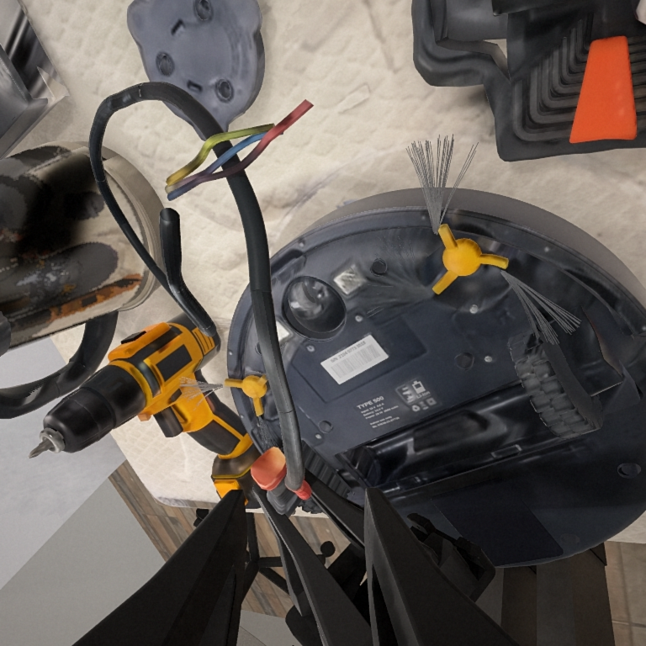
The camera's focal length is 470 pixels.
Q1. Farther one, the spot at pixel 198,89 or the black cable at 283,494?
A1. Farther: the spot at pixel 198,89

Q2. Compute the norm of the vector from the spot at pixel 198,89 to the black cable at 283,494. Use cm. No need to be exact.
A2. Looks like 28 cm.

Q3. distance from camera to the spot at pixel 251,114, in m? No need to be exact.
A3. Its depth is about 0.35 m.

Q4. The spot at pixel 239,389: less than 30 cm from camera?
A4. No.

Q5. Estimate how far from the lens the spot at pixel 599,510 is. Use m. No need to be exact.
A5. Estimated at 0.33 m.

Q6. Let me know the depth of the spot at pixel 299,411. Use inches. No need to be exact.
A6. 15 in or so.

